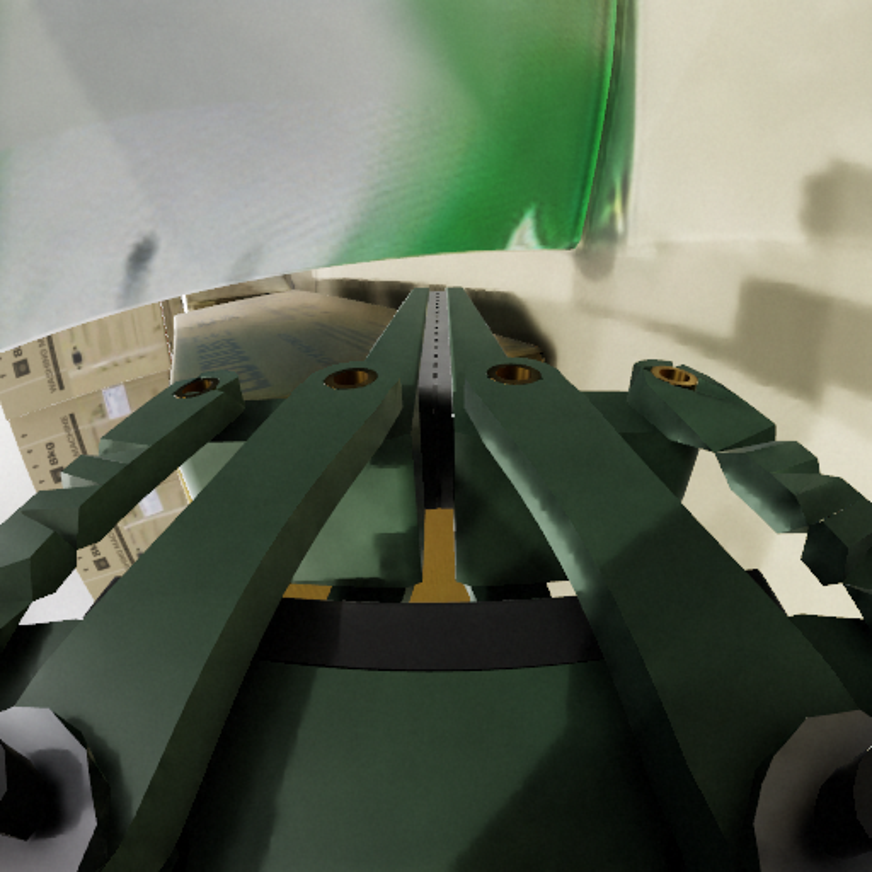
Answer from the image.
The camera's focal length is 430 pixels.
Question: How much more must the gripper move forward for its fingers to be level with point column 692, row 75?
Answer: 2.0 cm

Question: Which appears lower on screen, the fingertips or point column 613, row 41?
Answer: the fingertips

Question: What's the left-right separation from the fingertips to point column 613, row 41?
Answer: 6.4 cm right

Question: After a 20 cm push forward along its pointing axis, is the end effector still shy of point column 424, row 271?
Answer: no

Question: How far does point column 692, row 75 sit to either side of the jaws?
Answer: 8.4 cm right

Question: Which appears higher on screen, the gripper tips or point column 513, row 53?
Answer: point column 513, row 53

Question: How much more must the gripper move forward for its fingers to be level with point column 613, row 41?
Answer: 4.3 cm

